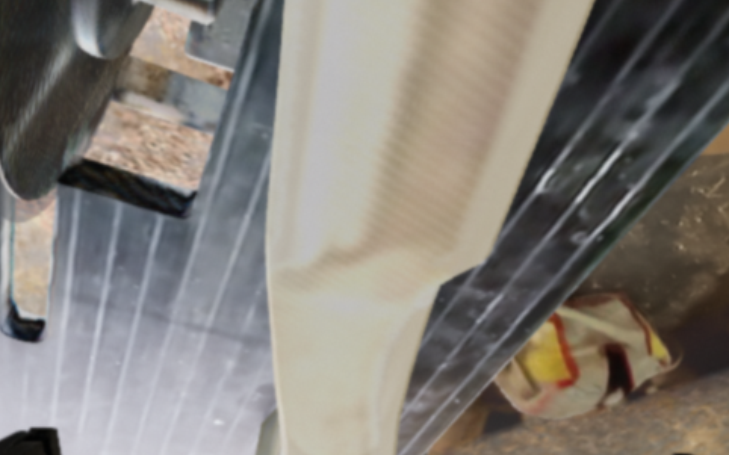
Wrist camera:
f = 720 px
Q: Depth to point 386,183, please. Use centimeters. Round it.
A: 14 cm
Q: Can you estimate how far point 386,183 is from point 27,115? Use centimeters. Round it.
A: 10 cm
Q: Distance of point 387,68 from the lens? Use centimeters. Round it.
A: 12 cm
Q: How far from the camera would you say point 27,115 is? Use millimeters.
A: 186 mm
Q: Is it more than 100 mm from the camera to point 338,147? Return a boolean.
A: true
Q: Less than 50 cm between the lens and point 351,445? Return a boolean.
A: true
